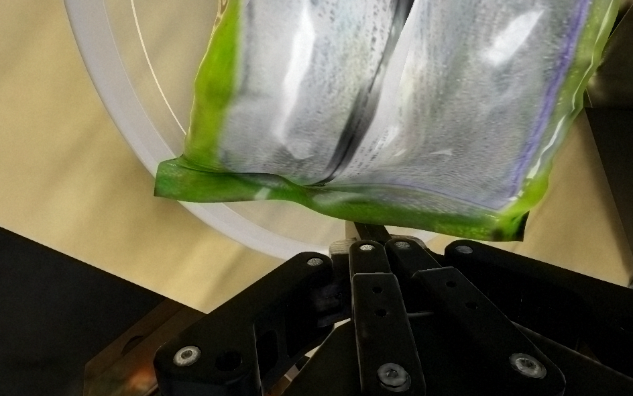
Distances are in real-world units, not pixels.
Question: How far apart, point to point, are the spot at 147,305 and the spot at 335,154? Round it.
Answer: 88 cm

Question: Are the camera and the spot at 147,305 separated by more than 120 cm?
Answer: no

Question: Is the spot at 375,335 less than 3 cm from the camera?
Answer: no

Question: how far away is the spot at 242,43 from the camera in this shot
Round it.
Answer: 11 cm

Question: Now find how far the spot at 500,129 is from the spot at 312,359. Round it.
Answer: 10 cm

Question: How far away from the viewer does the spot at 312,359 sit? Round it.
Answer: 8 cm

